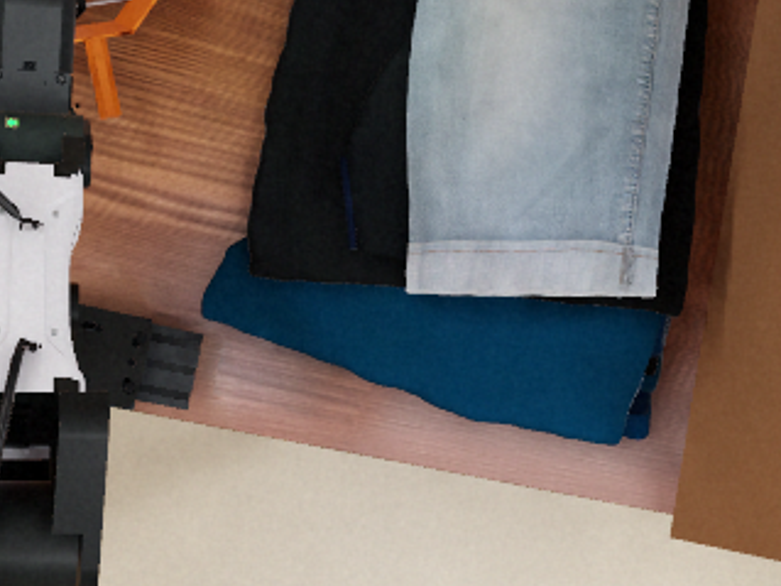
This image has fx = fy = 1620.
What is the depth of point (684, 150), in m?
1.329
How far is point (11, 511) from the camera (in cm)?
86.9
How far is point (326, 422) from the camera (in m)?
1.306
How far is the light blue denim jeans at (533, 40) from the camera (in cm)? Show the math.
True span ≈ 22.2 cm
Edges: (413, 25), (682, 59)
Apparent span = √((682 - 413)² + (59 - 25)²) = 271 px
Distance = focal length · true span / apparent span = 1620 · 22.2 / 271 = 132.7 cm
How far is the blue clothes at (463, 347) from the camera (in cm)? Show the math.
True span ≈ 38.6 cm
Edges: (200, 299), (658, 383)
Apparent span = √((658 - 200)² + (383 - 299)²) = 466 px
Distance = focal length · true span / apparent span = 1620 · 38.6 / 466 = 134.2 cm
